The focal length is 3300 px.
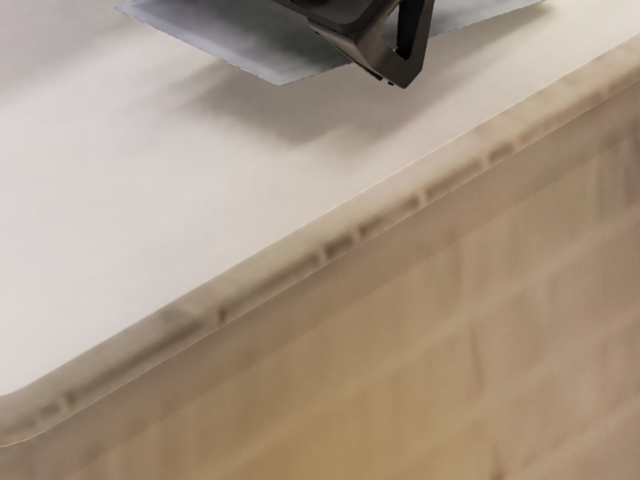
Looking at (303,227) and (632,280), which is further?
(632,280)

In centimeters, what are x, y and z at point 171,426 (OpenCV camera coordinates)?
(-4.7, 5.9, 104.5)

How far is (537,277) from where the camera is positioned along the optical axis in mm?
1185

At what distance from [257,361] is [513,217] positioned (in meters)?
0.133

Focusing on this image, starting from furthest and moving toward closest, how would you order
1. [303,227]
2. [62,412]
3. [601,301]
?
[601,301] → [303,227] → [62,412]

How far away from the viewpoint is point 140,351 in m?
1.008

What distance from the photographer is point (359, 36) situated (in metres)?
1.102

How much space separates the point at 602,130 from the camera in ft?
3.870

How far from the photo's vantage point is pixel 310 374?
3.594 feet

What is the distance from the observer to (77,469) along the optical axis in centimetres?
101.6

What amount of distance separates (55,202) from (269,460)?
11.7 cm

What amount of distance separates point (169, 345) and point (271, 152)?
158 mm

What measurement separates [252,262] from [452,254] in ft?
0.354

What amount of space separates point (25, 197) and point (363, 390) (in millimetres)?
134

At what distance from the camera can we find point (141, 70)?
1208 millimetres

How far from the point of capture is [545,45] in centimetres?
122.7

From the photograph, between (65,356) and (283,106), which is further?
(283,106)

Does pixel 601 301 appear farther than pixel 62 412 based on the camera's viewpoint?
Yes

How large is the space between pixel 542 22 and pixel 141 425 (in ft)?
0.947

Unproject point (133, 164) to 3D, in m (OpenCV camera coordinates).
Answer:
(-0.065, -0.026, 1.150)

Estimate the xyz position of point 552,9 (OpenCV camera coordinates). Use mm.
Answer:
(88, -87, 1252)

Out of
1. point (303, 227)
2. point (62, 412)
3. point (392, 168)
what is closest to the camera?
point (62, 412)

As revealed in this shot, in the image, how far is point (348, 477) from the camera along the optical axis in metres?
1.139
